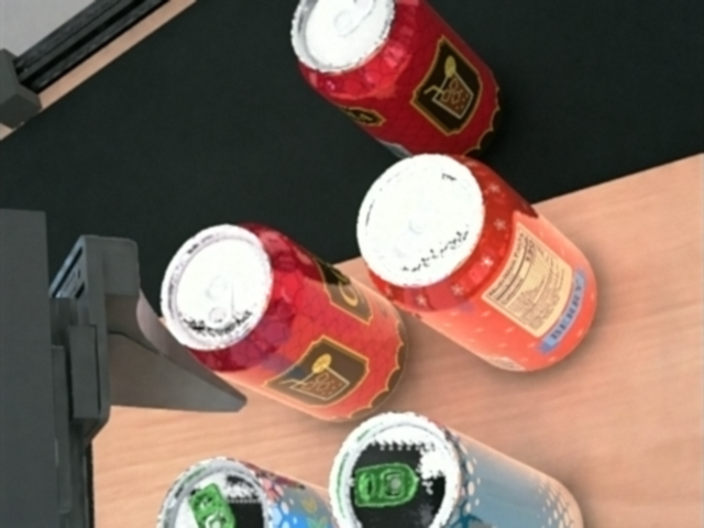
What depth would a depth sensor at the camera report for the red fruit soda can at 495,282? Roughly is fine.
22 inches

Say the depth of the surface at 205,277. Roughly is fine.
23 inches

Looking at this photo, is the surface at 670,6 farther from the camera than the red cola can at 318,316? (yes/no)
yes

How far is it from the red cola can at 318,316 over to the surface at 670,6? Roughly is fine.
10 inches

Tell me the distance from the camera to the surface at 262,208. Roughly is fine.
31 inches

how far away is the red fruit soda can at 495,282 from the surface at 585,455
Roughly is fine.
4 inches

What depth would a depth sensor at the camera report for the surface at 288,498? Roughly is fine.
21 inches

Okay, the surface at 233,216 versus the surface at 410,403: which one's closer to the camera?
the surface at 410,403

